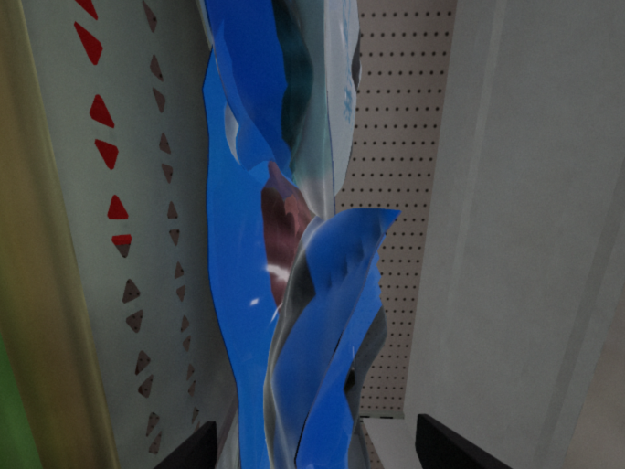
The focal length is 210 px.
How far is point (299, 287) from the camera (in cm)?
8.1
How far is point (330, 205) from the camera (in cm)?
8.0
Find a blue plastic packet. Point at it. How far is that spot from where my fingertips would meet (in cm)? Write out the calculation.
Where the fingertips would meet: pixel (315, 430), depth ≈ 7.1 cm
Blue plastic packet: pixel (315, 328), depth ≈ 6.1 cm
Forward = object depth − fingertip depth = 6.1 − 7.1 = -1.0 cm
Right of the fingertips ≈ -0.1 cm
Down from the fingertips ≈ -3.9 cm
Straight-line distance = √(forward² + right² + down²) = √((-1.0)² + (-0.1)² + (-3.9)²) = 4.0 cm
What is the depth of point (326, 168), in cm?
7.9
